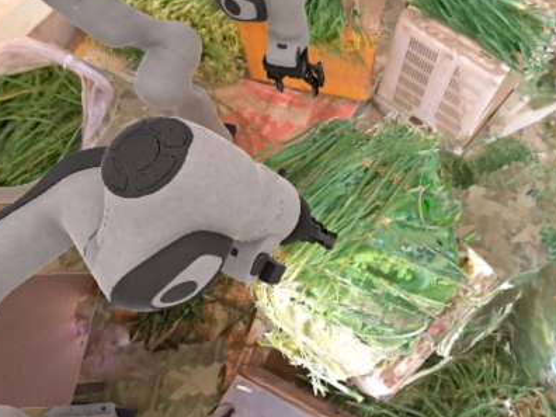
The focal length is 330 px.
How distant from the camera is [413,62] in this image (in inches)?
40.90

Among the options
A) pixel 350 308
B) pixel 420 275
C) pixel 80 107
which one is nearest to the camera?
pixel 350 308

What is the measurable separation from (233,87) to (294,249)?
1000mm

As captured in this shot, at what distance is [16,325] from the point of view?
928mm

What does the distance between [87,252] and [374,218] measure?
400mm

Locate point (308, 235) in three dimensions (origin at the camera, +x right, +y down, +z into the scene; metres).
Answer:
(0.049, 0.038, 0.442)

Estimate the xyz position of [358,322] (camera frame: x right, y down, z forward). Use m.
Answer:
(0.151, 0.206, 0.552)

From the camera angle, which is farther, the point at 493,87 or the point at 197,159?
the point at 493,87

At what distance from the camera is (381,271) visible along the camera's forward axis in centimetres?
55.7

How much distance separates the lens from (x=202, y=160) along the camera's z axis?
271 millimetres

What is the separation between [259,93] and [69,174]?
1.119m

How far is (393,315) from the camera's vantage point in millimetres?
567

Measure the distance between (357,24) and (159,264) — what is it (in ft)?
3.404

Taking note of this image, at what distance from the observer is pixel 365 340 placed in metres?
0.549

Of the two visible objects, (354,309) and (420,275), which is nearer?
(354,309)

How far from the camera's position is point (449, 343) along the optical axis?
656 mm

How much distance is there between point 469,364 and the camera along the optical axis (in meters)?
0.813
